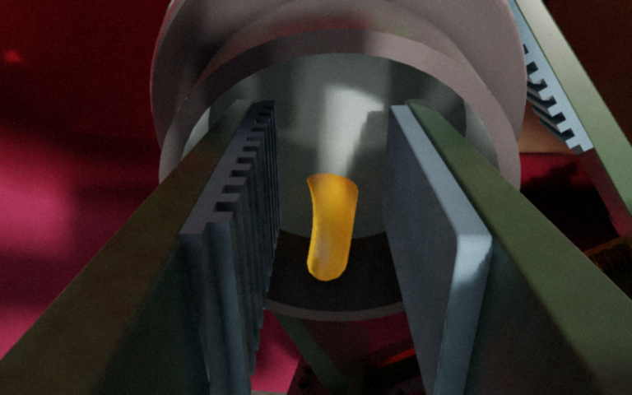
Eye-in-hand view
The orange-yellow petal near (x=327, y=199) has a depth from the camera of ten centimetres.
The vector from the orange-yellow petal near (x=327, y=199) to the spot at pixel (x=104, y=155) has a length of eleven centimetres.
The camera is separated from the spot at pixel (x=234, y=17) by seven centimetres.
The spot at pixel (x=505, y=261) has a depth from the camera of four centimetres.
